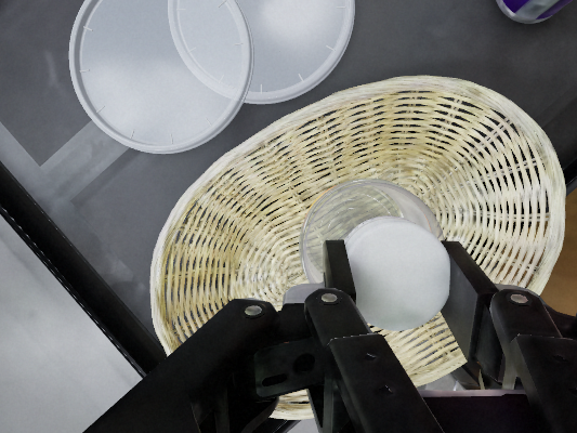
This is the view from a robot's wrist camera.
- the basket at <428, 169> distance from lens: 0.31 m.
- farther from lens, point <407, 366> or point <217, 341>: Point <407, 366>.
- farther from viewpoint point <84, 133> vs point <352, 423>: Point <84, 133>.
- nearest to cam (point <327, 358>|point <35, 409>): Point <327, 358>.
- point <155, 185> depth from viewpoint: 0.32 m.
